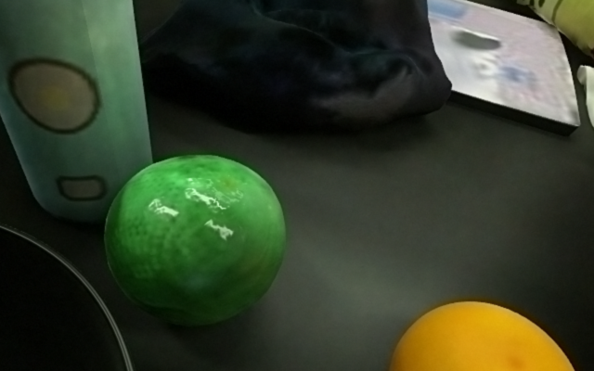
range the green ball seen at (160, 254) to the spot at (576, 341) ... 23.3 cm.
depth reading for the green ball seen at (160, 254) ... 16.6 cm.
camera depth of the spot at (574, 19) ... 47.8 cm.
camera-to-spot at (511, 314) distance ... 18.7 cm.
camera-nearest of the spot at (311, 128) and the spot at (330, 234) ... The spot at (330, 234).
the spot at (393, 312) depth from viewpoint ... 23.9 cm.
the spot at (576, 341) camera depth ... 24.2 cm.
